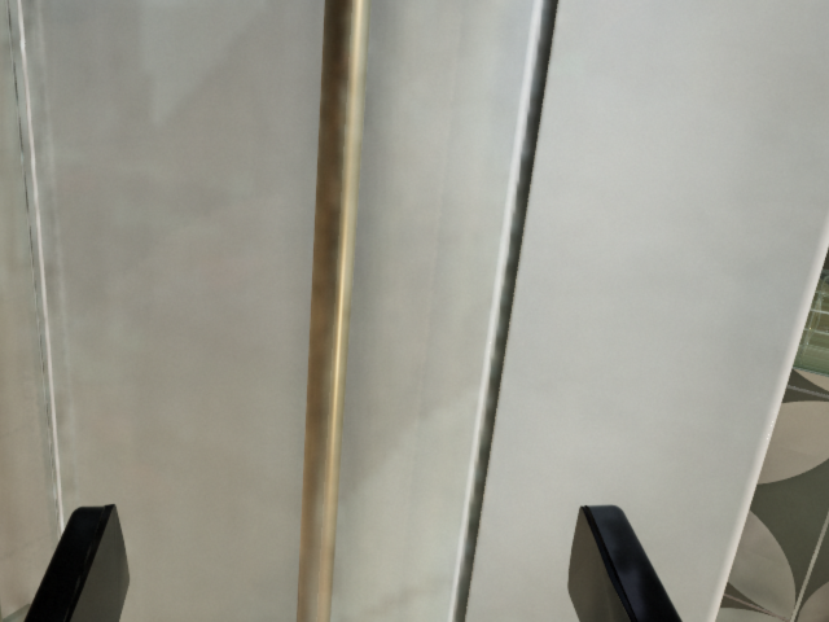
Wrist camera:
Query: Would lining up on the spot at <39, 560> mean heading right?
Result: No
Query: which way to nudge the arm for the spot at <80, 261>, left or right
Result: Left
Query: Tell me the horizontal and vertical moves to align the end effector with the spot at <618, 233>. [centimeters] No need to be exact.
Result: Right 7 centimetres / up 3 centimetres
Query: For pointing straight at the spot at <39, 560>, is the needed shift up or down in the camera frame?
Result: Down
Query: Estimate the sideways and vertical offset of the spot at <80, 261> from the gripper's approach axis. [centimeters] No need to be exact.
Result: Left 12 centimetres / down 3 centimetres
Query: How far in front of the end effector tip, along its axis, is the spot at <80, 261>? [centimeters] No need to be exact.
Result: About 19 centimetres
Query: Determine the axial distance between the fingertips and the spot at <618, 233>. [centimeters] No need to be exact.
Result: About 6 centimetres
